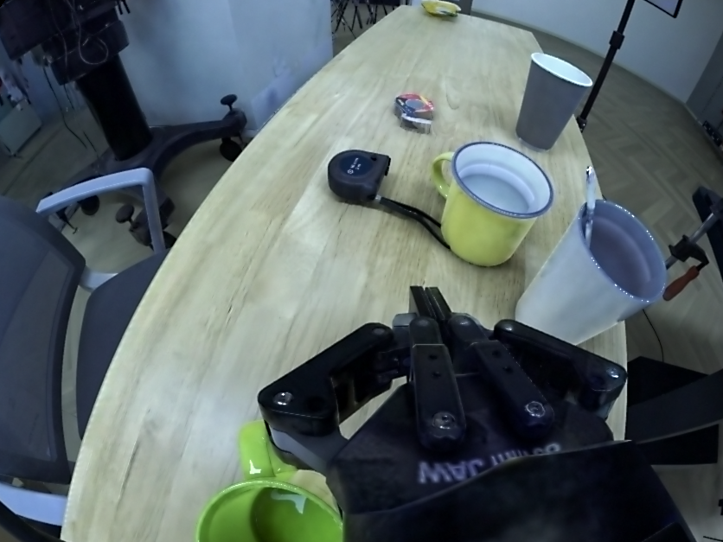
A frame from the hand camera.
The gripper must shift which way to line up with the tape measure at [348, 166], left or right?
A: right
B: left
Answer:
B: left
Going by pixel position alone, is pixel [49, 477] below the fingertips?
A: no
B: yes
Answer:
B: yes
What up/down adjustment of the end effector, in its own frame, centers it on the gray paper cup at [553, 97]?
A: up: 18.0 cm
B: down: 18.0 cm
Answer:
A: up: 18.0 cm
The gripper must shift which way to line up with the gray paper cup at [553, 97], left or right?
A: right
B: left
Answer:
A: right
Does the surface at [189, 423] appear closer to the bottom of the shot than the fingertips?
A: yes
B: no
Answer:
A: yes
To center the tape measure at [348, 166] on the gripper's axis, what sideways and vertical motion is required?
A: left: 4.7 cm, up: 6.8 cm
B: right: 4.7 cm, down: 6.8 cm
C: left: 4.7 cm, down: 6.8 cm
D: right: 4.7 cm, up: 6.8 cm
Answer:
A: left: 4.7 cm, up: 6.8 cm
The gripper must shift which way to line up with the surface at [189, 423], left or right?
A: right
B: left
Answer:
B: left
